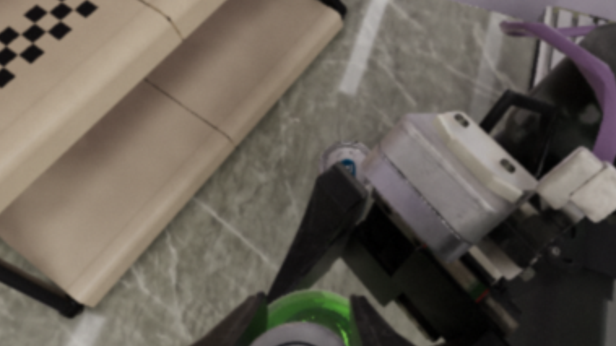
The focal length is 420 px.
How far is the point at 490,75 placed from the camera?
0.558m

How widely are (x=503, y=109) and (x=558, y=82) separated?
3.9 cm

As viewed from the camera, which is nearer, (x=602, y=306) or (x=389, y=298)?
(x=389, y=298)

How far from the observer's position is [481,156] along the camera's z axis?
0.123 meters

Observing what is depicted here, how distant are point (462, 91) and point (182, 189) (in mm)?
376

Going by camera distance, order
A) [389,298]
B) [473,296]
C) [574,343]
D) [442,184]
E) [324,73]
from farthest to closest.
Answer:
[324,73], [574,343], [389,298], [473,296], [442,184]

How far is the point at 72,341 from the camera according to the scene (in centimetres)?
45.8

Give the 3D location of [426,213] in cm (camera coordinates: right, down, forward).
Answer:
(3.5, 1.2, 11.9)

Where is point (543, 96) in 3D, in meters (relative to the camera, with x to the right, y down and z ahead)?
(0.104, -0.034, 0.176)

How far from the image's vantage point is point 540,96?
17.9 cm

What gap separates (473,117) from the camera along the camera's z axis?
536 mm

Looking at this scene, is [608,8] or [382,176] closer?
[382,176]

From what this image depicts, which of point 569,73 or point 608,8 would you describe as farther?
point 608,8

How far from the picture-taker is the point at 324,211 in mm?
185

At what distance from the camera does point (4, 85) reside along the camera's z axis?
0.982ft

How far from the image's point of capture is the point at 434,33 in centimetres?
58.6

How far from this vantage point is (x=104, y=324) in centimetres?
46.3

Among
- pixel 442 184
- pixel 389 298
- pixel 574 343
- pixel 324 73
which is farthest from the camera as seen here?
pixel 324 73

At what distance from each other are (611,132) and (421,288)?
0.101 meters

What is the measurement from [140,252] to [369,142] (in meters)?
0.294

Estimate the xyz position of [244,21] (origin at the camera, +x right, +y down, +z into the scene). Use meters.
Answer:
(-0.082, -0.200, 0.566)

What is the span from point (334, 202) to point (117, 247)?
36.3 cm

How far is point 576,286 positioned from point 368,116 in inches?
12.52
